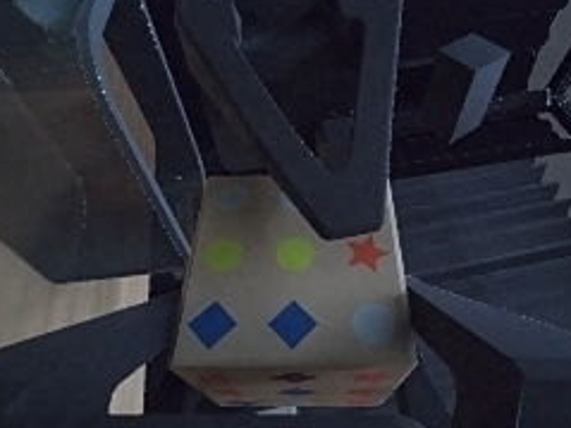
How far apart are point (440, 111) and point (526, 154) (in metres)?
1.604

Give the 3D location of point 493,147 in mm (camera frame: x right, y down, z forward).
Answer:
(956, -300, 1562)

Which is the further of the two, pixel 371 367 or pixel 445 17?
pixel 445 17

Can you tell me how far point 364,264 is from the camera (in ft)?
0.303

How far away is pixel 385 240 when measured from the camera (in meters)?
0.096

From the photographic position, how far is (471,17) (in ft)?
4.605

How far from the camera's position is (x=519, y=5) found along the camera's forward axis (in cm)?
138.2

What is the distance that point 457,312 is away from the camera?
0.066m

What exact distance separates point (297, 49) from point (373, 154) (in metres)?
0.043

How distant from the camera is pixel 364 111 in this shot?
0.308 ft

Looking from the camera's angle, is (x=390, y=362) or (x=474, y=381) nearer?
(x=474, y=381)

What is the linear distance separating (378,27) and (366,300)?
0.245 ft

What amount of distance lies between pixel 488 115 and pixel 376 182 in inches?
71.32

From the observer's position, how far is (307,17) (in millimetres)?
112

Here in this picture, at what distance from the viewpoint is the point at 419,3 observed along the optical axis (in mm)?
1360

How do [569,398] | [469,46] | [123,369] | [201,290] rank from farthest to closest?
1. [469,46]
2. [201,290]
3. [123,369]
4. [569,398]

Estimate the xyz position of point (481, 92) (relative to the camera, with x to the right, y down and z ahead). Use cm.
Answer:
(9.7, -5.8, 16.8)
